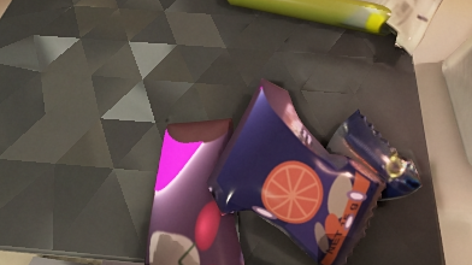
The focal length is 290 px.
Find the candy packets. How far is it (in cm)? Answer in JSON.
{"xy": [319, 221], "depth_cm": 11.9}
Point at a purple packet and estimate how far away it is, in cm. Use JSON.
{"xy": [187, 255], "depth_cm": 11.3}
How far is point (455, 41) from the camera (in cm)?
23.1
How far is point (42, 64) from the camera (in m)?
0.171
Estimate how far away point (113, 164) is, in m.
0.145
